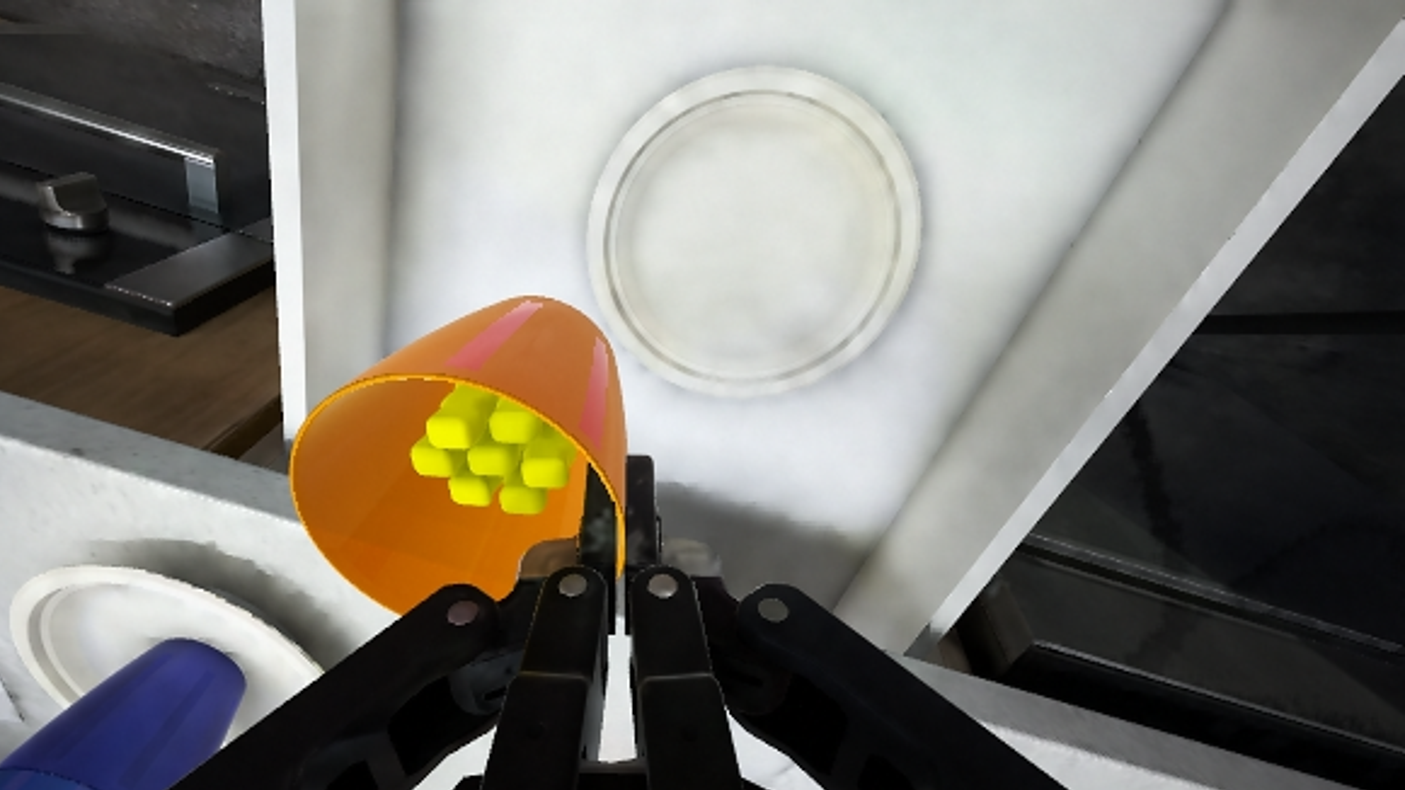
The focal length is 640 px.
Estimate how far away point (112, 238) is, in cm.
45.0
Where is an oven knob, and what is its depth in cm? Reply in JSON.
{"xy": [83, 209], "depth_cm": 44.0}
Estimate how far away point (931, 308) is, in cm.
36.6
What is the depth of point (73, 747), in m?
0.265
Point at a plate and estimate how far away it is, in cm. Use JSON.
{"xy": [759, 289], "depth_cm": 37.1}
